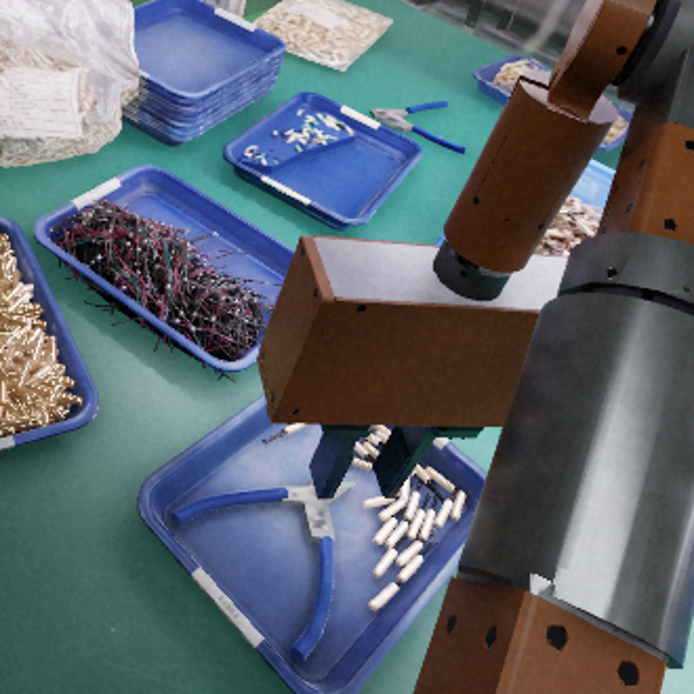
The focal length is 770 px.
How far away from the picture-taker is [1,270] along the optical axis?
1.807 ft

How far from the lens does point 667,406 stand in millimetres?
223

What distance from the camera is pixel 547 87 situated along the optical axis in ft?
1.031

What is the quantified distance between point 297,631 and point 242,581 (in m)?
0.042

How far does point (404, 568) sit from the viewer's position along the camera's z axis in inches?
20.98

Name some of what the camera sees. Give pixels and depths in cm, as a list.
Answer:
- small blue tray [337,177]: 83.8 cm
- small terminals [308,125]: 87.6 cm
- empty blue tray [167,30]: 84.6 cm

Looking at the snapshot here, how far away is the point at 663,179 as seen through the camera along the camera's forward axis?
254 mm

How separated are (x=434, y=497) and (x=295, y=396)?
0.235 metres

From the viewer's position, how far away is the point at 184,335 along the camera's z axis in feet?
1.929

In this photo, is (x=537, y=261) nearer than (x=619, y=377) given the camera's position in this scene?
No

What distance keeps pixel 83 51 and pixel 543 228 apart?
0.491 metres

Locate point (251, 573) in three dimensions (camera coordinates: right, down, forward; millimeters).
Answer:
(-61, 136, 496)

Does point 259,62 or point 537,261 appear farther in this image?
point 259,62

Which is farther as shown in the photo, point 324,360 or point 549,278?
point 549,278

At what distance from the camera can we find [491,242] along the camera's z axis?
13.41 inches

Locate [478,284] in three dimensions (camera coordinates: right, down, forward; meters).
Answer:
(0.058, -0.029, 0.360)

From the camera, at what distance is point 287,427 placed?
1.881 ft

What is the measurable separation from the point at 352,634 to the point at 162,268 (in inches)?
11.25
